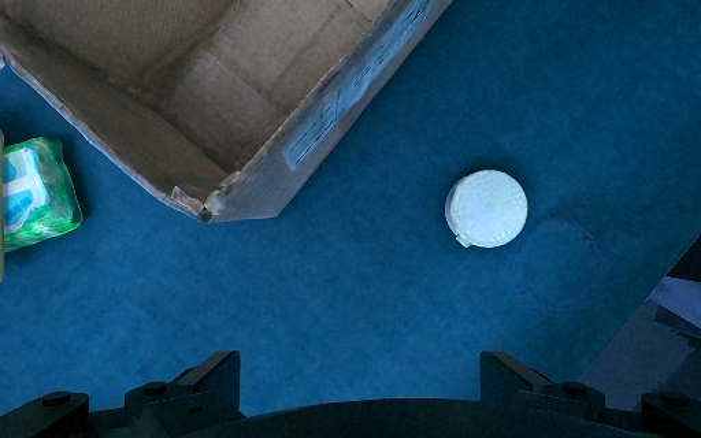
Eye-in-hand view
Which way and how far, on each of its three axes, should the hand travel to reach the white round container, in millimeters? Use a full sentence.
Answer:
Measured from the fingertips in the gripper frame, the white round container lies 93 mm right, 64 mm up and 159 mm forward.
Which way and how far, on each of its three axes, should the hand travel to reach the green pack, in millimeters? Use a full sentence.
Answer:
Measured from the fingertips in the gripper frame, the green pack lies 221 mm left, 75 mm up and 149 mm forward.
Which way and how far, on each of its three axes, should the hand travel to reach the spot at (385, 25), in millimeters? Use a full sentence.
Answer:
Measured from the fingertips in the gripper frame, the spot at (385, 25) lies 12 mm right, 140 mm up and 31 mm forward.
Which way and how far, on each of its three axes, should the hand travel to reach the spot at (489, 204), in millimeters? Use a full sentence.
Answer:
Measured from the fingertips in the gripper frame, the spot at (489, 204) lies 98 mm right, 74 mm up and 158 mm forward.
Which way and how far, on each of its three axes, should the hand travel to reach the spot at (190, 123), in millimeters? Use a full sentence.
Answer:
Measured from the fingertips in the gripper frame, the spot at (190, 123) lies 124 mm left, 137 mm up and 169 mm forward.
